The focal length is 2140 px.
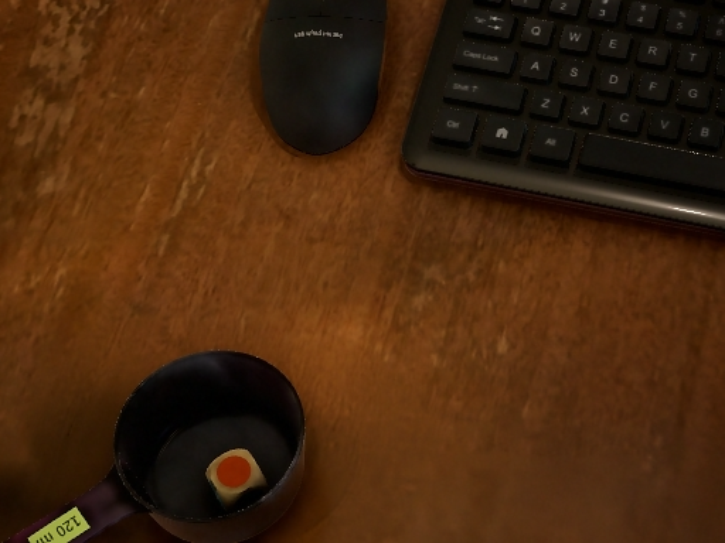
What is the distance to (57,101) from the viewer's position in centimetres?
106.9

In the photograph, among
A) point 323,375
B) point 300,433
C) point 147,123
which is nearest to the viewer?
point 300,433

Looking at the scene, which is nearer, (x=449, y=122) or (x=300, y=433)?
(x=300, y=433)

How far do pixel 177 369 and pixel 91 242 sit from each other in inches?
4.36

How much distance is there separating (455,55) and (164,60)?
150 mm

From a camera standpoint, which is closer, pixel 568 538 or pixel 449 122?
pixel 568 538

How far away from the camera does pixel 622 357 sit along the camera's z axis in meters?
0.961

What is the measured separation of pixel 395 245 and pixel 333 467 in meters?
0.117

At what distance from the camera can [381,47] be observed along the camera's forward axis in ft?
3.410

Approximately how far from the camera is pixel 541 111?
1.012 metres

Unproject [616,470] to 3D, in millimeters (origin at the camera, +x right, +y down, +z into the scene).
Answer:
(111, 87, 933)

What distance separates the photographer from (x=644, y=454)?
3.069 ft

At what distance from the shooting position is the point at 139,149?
104.8 centimetres

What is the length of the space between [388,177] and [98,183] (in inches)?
5.58

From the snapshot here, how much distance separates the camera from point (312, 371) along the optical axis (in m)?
0.974

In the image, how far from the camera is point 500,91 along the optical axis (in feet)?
3.347

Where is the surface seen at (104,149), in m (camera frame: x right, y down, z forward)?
(-0.127, -0.060, 1.051)
